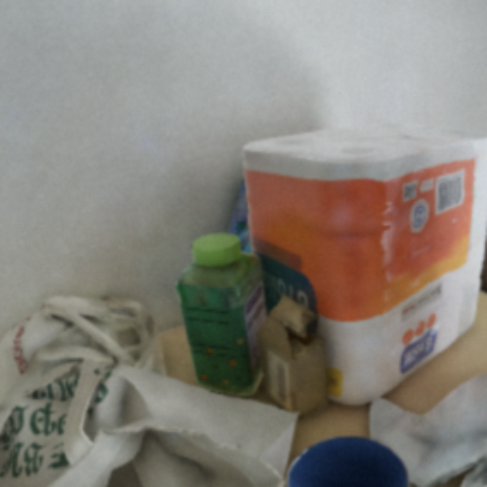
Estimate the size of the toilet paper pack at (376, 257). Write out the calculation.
Actual size ≈ 35.7 cm
Endpoints: (365, 124), (388, 392)
Apparent size = √((388 − 365)² + (392 − 124)²) = 269 px
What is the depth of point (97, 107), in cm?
53.4
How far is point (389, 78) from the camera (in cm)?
75.9
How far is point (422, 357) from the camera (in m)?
0.53
